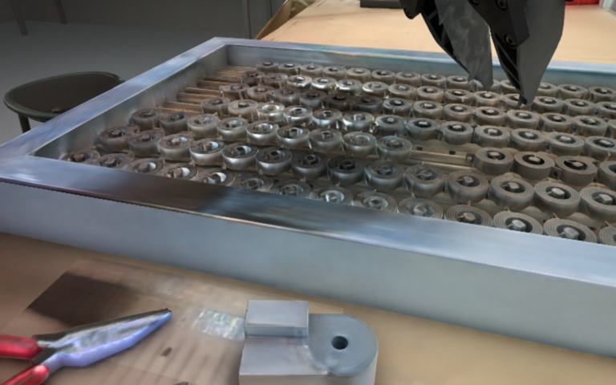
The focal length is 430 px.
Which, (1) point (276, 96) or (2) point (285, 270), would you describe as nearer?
(2) point (285, 270)

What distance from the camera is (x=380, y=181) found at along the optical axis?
0.234 m

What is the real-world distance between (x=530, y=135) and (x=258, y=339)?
22.0 centimetres

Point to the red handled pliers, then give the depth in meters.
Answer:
(99, 346), 0.164 meters

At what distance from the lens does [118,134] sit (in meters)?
0.282

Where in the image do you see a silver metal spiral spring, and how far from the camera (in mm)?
(325, 138), 277 mm

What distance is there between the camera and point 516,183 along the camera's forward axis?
226mm

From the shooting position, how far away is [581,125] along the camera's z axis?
0.950 feet

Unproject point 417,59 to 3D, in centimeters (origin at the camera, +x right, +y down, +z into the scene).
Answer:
(9.9, -11.9, 39.0)

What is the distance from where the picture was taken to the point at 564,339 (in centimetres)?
16.9

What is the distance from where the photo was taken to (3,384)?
0.487 ft

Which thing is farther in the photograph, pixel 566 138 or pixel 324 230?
pixel 566 138

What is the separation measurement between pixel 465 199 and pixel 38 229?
224 mm

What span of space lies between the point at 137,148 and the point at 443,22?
19.2cm

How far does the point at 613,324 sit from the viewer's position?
15.8 centimetres

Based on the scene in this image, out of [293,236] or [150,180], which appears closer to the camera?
[293,236]

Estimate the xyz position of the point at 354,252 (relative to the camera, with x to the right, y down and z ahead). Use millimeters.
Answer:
(19, 24, 175)

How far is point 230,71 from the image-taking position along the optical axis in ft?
1.364

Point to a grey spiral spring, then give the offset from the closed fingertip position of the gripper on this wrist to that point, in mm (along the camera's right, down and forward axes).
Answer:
(538, 164), offset (131, -66, 138)

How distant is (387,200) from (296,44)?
26.7 cm
